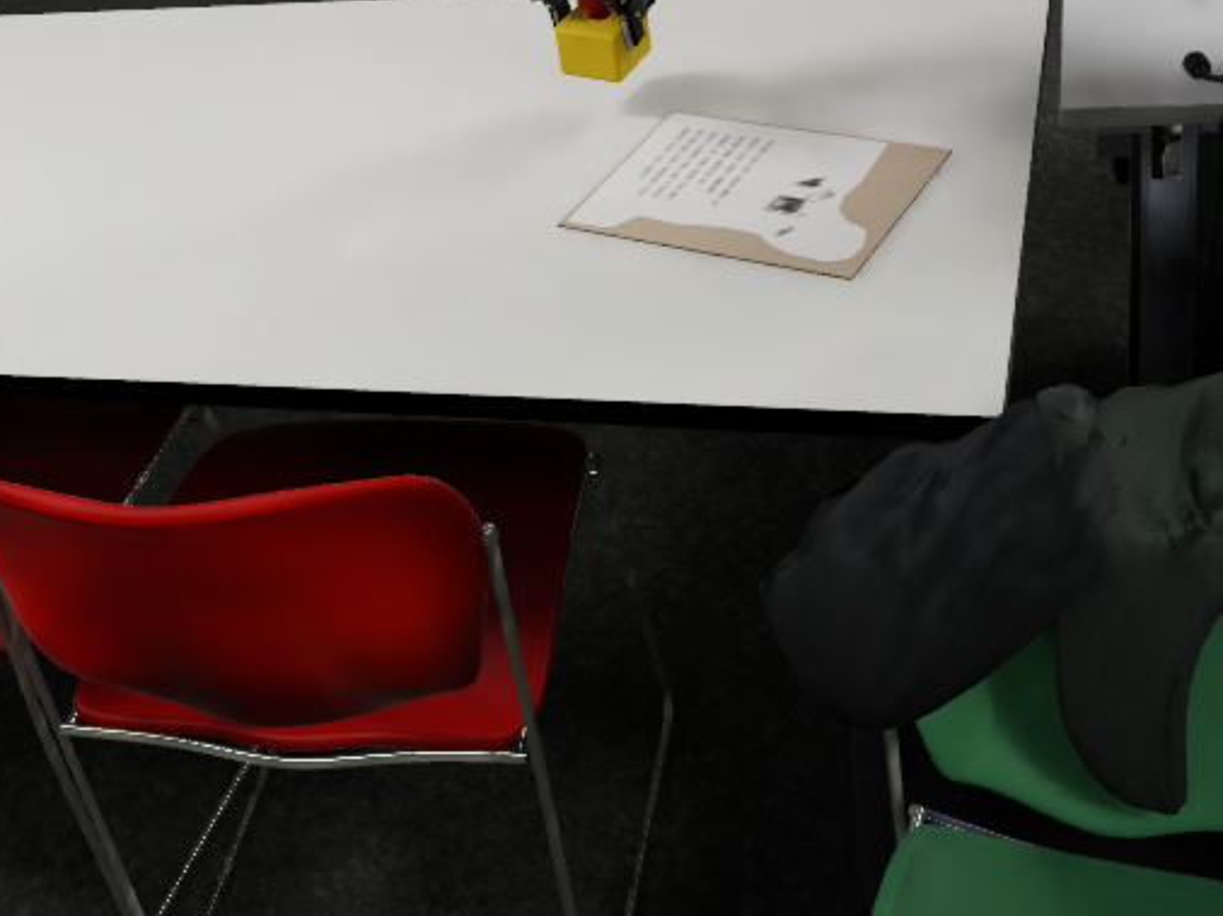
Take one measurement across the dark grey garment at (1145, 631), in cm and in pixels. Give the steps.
Real span ≈ 30.5 cm
Opposite edges: (1130, 386), (1156, 811)
Span in the image = √((1156 − 1130)² + (811 − 386)²) = 426 px
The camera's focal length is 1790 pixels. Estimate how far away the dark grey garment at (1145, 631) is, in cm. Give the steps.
Depth = focal length × real span / span in the image = 1790 × 30.5 / 426 = 128.2 cm
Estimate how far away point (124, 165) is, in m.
1.925
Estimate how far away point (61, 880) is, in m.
2.089
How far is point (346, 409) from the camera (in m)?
1.520
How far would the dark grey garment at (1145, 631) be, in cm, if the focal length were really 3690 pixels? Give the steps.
Depth = focal length × real span / span in the image = 3690 × 30.5 / 426 = 264.2 cm
